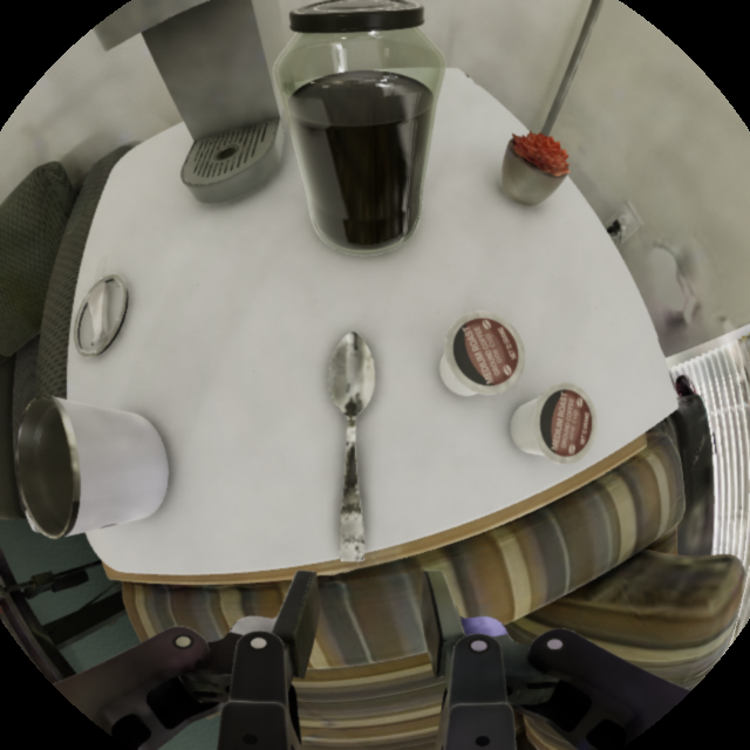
How far the fingers are from the silver spoon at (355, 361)? In centimetres, please. Answer in a sentence.

From the fingertips, the distance to the silver spoon comes to 14.6 cm.

Determine whether the gripper is lined up with the coffee pod at (497, 349) to a tolerance of 5 cm.

Nope

From the wrist camera, does the white mug at (89, 447) show up left or right of the gripper? Answer in a sentence.

Relative to my fingers, the white mug at (89, 447) is on my left.

Let me know if the dark jar at (374, 177) or the potted succulent is nearer to the fingertips. Answer in a sentence.

Looking at the dark jar at (374, 177) and the potted succulent, the one closer to the robot's fingers is the dark jar.

How far vertically does the white mug at (89, 447) sit from the gripper's forward line, in the gripper's own frame? In centimetres, please. Answer in a sentence.

Aligning the fingers with the white mug at (89, 447), as seen in the wrist camera, takes a vertical move of 4.0 cm up.

